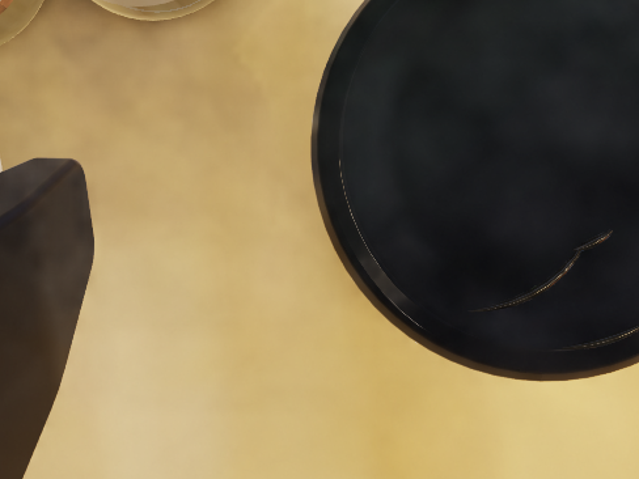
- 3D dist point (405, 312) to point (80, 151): 15 cm
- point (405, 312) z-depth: 13 cm
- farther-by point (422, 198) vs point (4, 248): 4 cm
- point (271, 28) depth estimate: 27 cm
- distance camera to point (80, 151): 27 cm
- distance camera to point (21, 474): 10 cm
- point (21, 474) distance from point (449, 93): 6 cm
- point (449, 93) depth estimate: 13 cm
